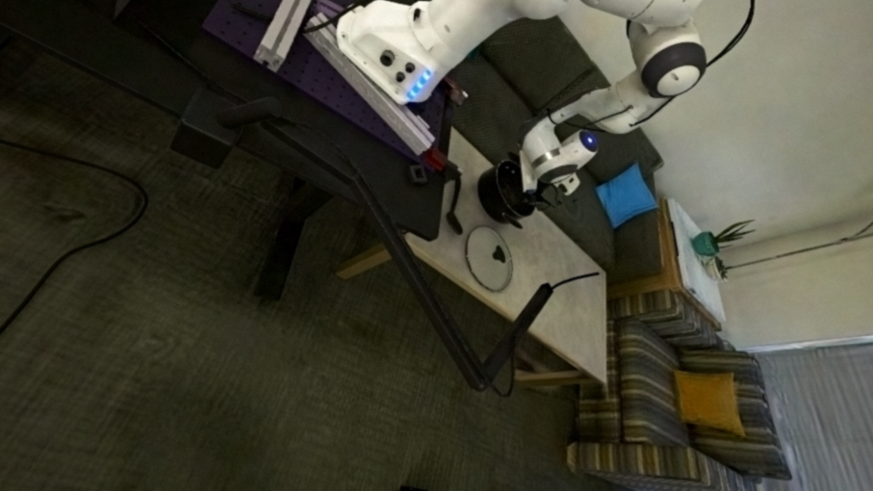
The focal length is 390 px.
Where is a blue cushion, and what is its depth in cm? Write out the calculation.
Position in the image: (630, 186)
Endpoints: (604, 206), (645, 185)
Apparent span = √((645 − 604)² + (206 − 185)²) = 46 px
Physical span ≈ 24.5 cm
Distance from the camera = focal length × physical span / apparent span = 390 × 24.5 / 46 = 207.7 cm
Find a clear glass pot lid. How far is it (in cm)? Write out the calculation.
Position in the image: (496, 266)
Endpoints: (473, 228), (503, 288)
Apparent span = √((503 − 473)² + (288 − 228)²) = 67 px
Physical span ≈ 23.1 cm
Distance from the camera = focal length × physical span / apparent span = 390 × 23.1 / 67 = 134.5 cm
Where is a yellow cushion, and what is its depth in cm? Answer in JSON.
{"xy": [710, 411], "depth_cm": 195.5}
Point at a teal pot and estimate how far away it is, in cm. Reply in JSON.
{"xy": [704, 245], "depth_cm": 225.3}
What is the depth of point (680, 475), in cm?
160.0
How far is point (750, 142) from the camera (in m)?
2.227
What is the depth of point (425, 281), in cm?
54.6
